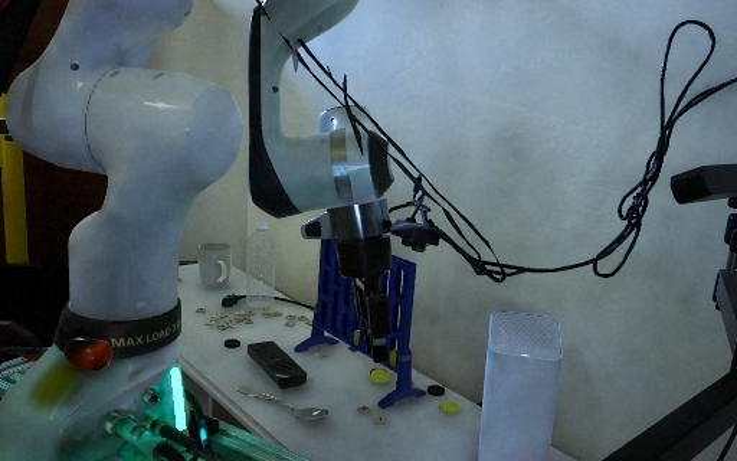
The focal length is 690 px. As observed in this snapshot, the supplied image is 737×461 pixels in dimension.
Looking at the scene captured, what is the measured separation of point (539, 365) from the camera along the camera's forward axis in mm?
945

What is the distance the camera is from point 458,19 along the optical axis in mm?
1215

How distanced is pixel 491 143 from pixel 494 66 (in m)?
0.128

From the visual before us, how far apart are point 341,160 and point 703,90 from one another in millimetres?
470

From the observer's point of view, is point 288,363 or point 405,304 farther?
point 288,363

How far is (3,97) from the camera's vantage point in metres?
2.114

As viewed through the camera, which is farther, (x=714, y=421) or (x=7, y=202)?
(x=7, y=202)

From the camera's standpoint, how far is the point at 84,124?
0.642 metres

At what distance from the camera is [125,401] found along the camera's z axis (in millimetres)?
686

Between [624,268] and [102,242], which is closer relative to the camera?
[102,242]

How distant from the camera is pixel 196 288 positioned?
168.3 centimetres

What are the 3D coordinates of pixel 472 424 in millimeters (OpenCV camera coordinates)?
(172, 319, 1131)

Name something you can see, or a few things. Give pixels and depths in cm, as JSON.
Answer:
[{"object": "black remote control", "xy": [278, 369], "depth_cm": 121.6}, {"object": "clear plastic water bottle", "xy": [256, 278], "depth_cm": 155.9}, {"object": "cup", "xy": [210, 255], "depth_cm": 166.2}, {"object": "white router", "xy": [511, 370], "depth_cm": 95.3}, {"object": "spoon", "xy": [301, 414], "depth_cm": 111.9}]

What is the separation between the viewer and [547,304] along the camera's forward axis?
111.1cm

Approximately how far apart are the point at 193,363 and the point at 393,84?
0.666 meters

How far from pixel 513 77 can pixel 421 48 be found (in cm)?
24.3

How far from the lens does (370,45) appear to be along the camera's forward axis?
1.428 meters

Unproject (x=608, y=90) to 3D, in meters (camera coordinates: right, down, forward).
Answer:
(0.344, -0.201, 0.985)
